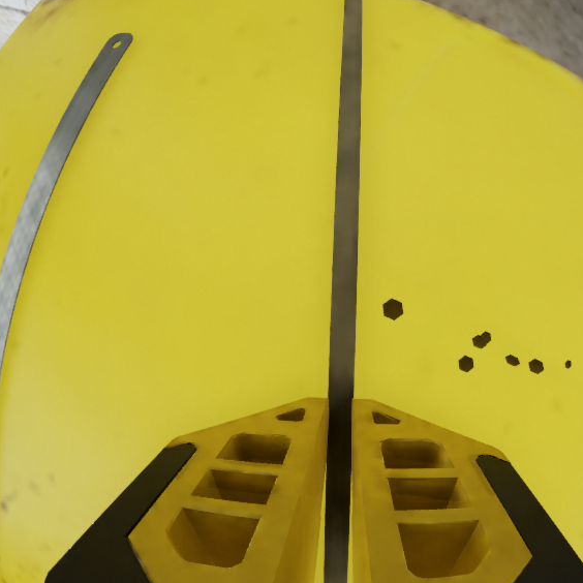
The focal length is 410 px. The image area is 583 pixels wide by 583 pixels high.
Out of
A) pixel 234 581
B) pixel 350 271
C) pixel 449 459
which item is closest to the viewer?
pixel 234 581

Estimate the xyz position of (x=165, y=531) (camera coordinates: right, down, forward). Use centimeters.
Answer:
(-1.7, 2.9, 4.3)

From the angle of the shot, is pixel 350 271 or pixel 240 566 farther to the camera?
pixel 350 271

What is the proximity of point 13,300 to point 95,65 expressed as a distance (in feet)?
0.291

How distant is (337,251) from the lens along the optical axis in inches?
3.91

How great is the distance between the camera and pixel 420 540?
45 mm

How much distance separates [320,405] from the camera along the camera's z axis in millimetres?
83

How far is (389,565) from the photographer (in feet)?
0.119

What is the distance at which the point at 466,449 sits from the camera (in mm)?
61

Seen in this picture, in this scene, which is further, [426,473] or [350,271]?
[350,271]

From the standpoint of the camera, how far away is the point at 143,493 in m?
0.050

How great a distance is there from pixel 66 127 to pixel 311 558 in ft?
0.487

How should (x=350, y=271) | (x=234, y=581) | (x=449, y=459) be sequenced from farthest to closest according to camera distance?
(x=350, y=271) → (x=449, y=459) → (x=234, y=581)

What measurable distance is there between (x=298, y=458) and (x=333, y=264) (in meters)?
0.051

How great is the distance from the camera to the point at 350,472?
0.090m

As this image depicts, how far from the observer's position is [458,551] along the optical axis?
1.83 inches

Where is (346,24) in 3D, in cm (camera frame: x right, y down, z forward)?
(1.5, -8.7, 11.2)

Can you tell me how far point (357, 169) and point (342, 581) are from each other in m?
0.108

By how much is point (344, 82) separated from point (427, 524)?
0.112 m

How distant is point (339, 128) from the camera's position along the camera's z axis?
0.345ft

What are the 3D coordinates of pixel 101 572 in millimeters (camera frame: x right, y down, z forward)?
(-22, 30, 34)

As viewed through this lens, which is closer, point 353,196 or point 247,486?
point 247,486
